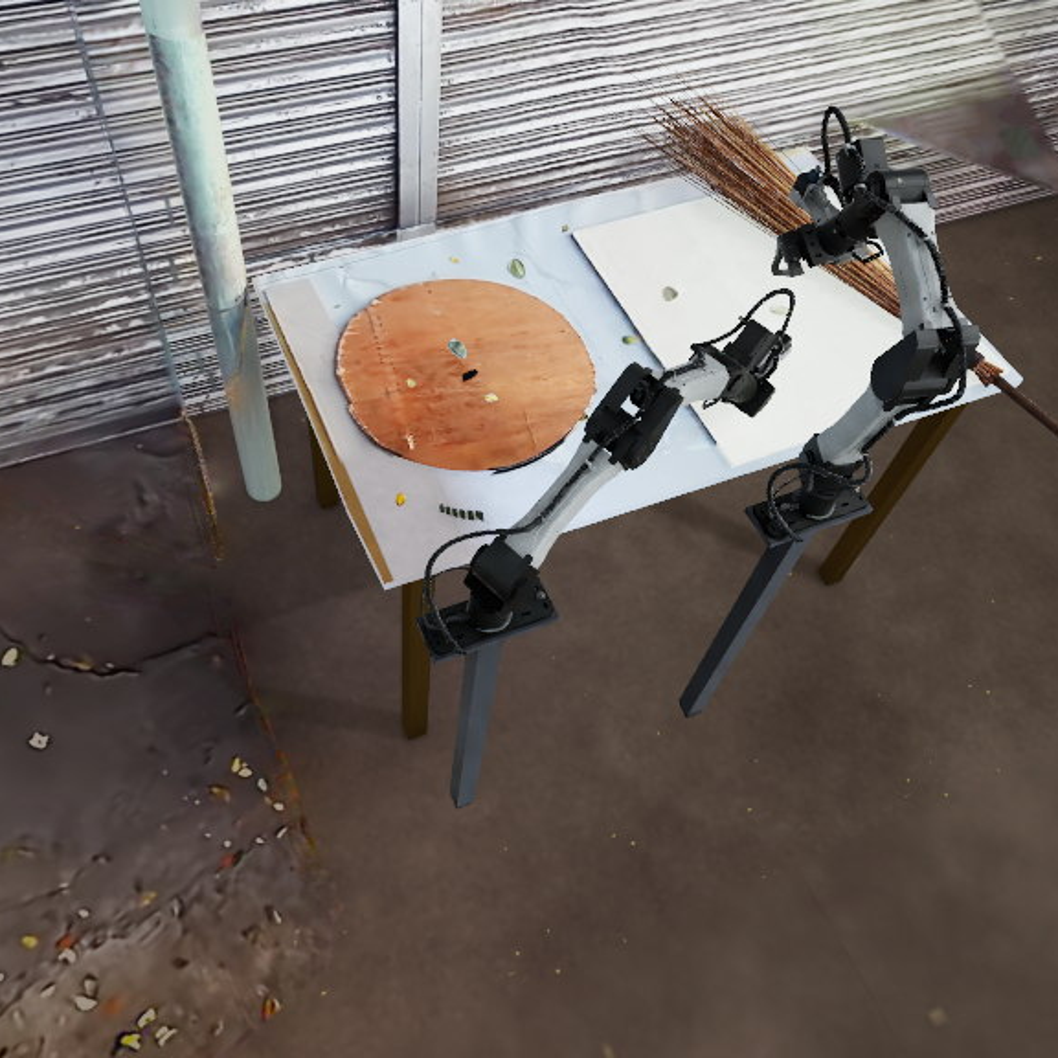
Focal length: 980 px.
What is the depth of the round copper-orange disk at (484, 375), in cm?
181.0
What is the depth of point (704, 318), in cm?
193.6
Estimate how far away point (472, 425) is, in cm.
175.0
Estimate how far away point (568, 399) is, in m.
1.80
